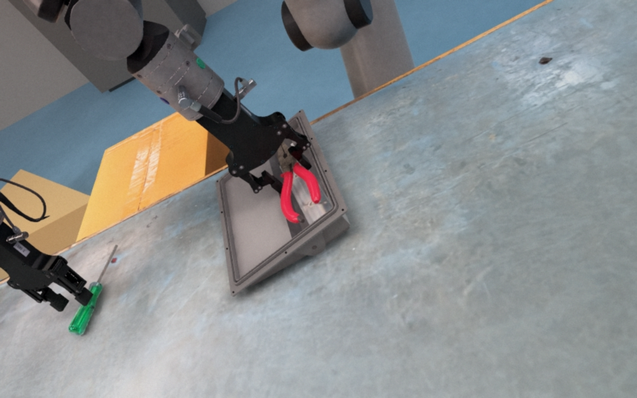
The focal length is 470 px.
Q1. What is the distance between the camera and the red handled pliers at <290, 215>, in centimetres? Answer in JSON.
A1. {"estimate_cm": 53.3}

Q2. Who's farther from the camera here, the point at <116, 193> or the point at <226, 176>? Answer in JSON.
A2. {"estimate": "point at <116, 193>"}

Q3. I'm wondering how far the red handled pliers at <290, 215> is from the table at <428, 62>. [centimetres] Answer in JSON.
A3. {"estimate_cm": 31.8}

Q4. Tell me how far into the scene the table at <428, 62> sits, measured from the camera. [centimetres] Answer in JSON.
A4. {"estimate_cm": 67.4}

